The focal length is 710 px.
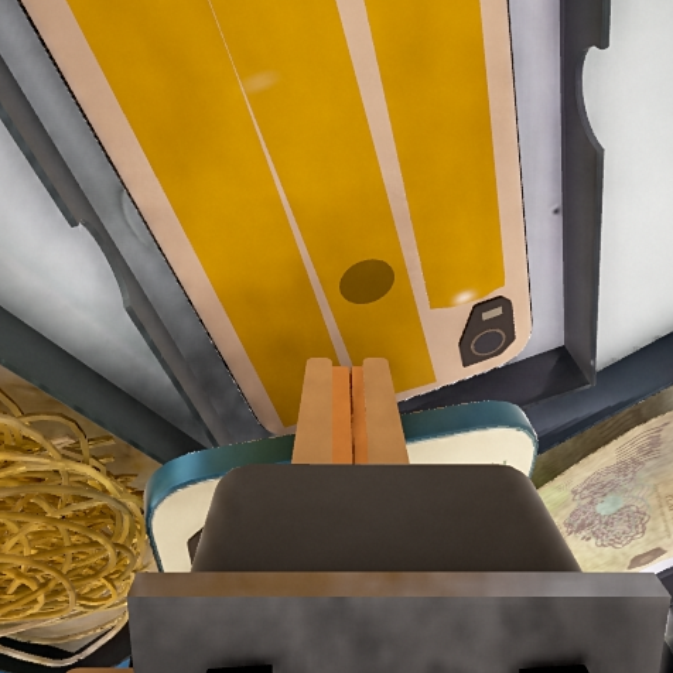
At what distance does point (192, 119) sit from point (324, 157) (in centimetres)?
2.6

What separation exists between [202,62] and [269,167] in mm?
23

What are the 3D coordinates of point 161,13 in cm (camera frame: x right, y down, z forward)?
(-2.7, -5.1, 11.2)

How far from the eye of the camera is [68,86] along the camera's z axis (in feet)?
0.384

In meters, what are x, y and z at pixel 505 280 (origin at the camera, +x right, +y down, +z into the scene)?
(0.040, -0.013, 0.171)

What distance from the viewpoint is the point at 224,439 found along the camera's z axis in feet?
0.620

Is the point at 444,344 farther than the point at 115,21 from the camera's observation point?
Yes

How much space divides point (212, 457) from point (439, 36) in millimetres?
85

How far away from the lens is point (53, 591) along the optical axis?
7.93 inches

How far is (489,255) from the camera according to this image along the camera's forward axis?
0.164m

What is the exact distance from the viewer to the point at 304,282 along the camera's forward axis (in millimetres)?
156

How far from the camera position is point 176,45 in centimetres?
11.6

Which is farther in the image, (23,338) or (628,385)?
(628,385)

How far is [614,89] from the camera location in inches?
6.07

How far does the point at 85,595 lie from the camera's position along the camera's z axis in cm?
21.4

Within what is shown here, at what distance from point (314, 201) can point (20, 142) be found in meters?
0.054

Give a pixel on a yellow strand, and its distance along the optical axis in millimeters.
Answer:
[0, 515], 165 millimeters
